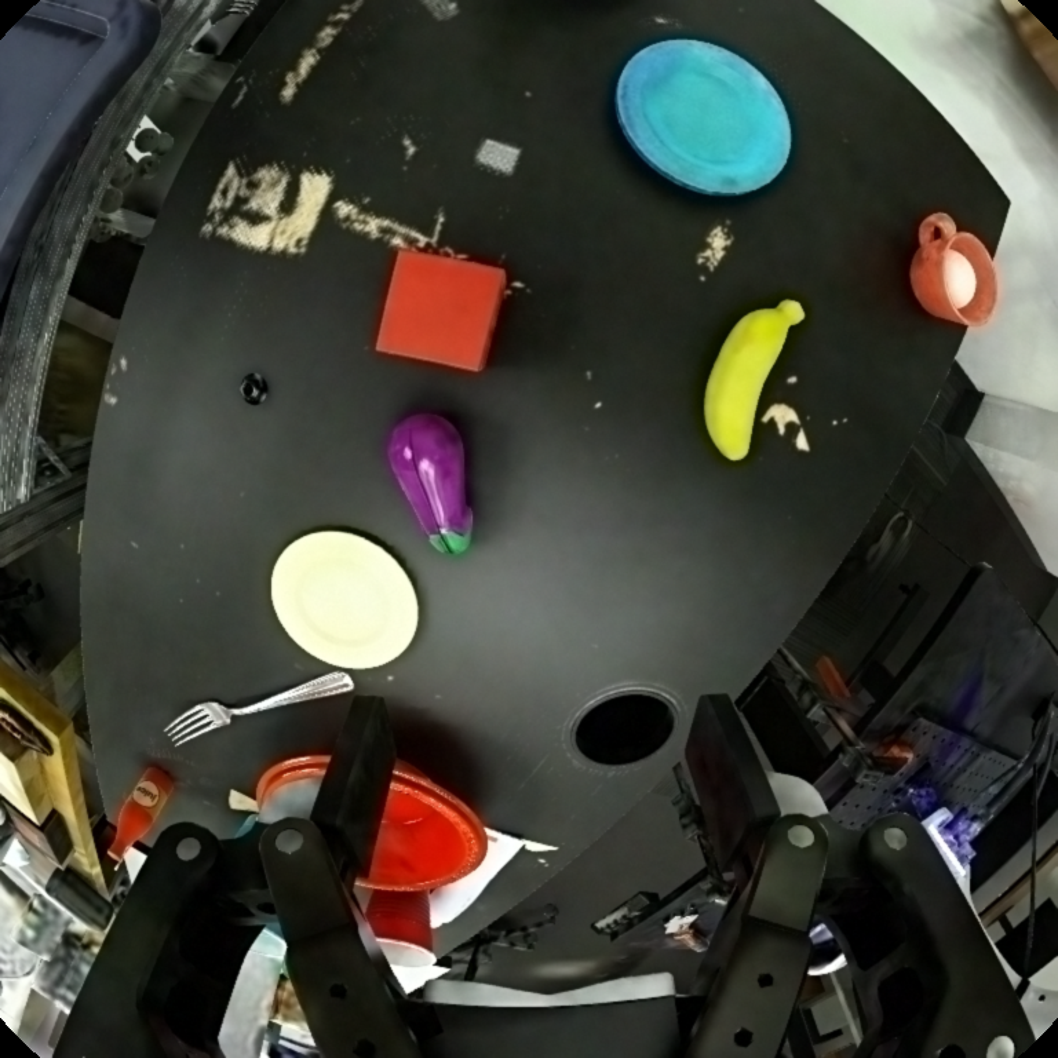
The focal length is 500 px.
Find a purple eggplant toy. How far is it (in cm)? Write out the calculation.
Position in the image: (444, 515)
Endpoints: (403, 489), (464, 479)
Span in the image = √((464 - 403)² + (489 - 479)²) = 62 px
Physical span ≈ 3.0 cm
Distance = focal length × physical span / span in the image = 500 × 3.0 / 62 = 24.2 cm
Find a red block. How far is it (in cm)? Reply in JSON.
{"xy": [467, 303], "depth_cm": 19.2}
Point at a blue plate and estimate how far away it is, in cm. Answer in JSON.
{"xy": [729, 143], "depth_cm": 19.2}
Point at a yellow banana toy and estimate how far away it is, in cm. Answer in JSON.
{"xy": [747, 374], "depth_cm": 22.1}
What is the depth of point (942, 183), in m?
0.195
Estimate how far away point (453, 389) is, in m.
0.248
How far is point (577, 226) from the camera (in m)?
0.219
